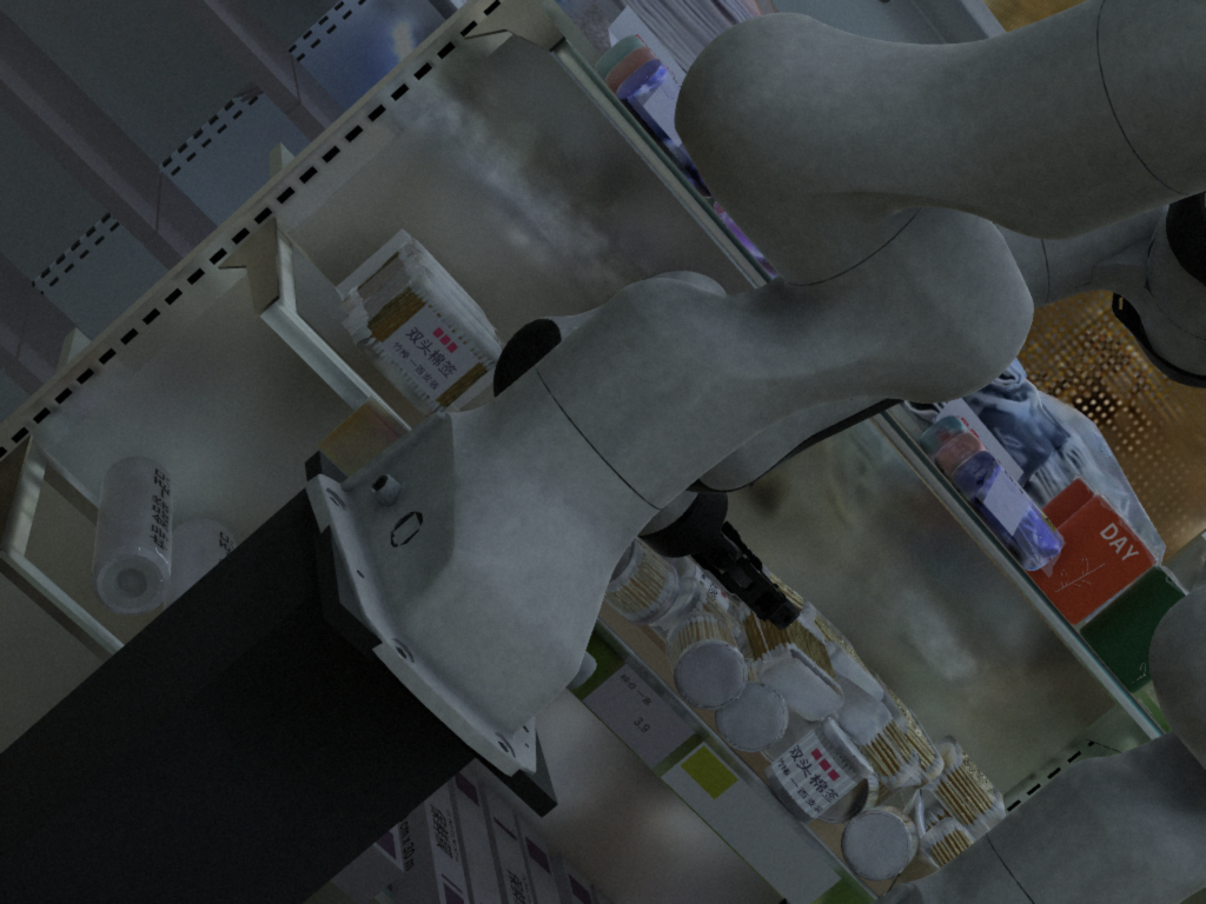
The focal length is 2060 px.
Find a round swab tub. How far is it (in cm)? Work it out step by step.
Pixel: (703, 671)
Opposite edges: (672, 671), (738, 649)
Apparent size = sqrt((738 - 672)^2 + (671 - 649)^2) = 70 px
Real size: about 5.6 cm
Distance = focal length * real size / apparent size = 2060 * 5.6 / 70 = 164.8 cm
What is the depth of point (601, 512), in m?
1.136
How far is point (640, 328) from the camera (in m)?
1.127
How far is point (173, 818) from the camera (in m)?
1.146
